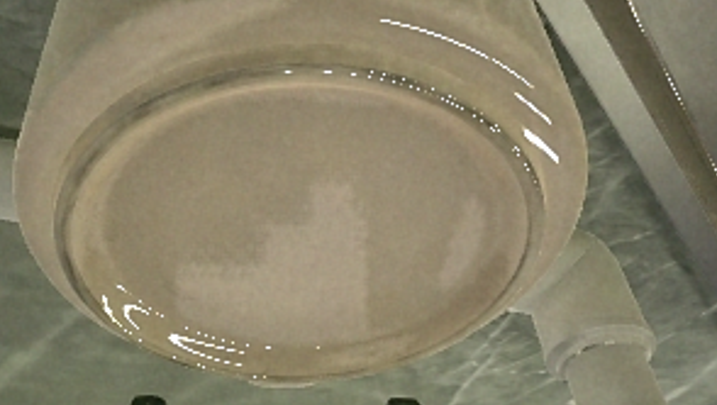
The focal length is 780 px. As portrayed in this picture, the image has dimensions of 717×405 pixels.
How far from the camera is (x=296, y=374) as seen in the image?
0.458 feet

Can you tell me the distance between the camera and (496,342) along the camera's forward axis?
1.166ft

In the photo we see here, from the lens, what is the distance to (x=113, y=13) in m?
0.094

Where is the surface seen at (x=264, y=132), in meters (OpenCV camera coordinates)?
(-0.012, -0.009, 0.101)

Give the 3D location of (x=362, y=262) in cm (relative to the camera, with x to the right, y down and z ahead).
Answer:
(0.0, 0.9, 12.3)

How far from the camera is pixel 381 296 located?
0.130 metres

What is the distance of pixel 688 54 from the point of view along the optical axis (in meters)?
0.245

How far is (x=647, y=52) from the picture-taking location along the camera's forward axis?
0.240 m

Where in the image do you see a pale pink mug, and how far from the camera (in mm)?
[223, 47], 90 mm

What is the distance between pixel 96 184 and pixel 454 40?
50mm

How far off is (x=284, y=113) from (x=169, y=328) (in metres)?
0.050

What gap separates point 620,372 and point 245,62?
197mm

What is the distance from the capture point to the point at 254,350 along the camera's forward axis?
0.451ft

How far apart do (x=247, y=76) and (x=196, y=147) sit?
17 millimetres

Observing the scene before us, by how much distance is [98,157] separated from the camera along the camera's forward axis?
97mm
